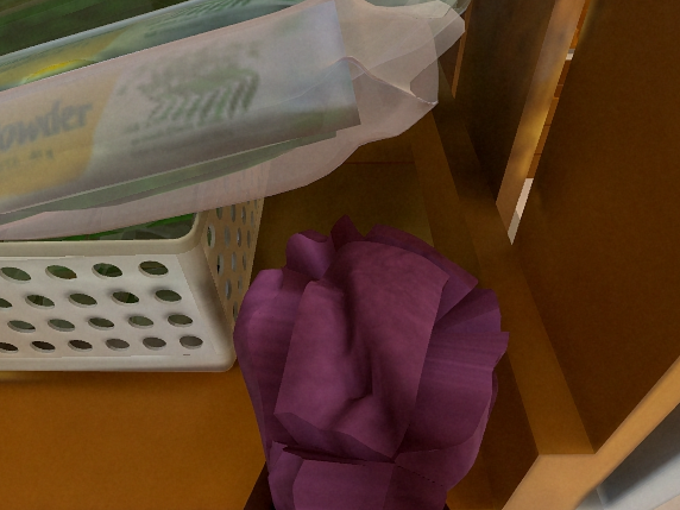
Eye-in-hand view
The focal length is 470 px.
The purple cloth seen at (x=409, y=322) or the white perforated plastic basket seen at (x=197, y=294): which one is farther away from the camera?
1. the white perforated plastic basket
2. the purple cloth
1.
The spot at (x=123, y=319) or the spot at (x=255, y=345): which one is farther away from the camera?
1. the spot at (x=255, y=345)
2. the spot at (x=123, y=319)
2.
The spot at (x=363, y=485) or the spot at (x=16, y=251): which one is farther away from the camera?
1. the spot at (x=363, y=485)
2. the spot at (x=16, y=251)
2.
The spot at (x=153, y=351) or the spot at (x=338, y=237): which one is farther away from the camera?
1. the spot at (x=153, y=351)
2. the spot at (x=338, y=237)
1.
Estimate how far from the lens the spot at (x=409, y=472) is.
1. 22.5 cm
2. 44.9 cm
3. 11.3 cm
3.
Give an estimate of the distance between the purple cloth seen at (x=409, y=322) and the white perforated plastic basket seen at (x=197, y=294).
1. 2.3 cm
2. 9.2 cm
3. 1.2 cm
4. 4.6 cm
2.
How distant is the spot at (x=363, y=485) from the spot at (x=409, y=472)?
1.1 cm.
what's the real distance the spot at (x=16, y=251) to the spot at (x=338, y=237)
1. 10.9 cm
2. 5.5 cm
1.
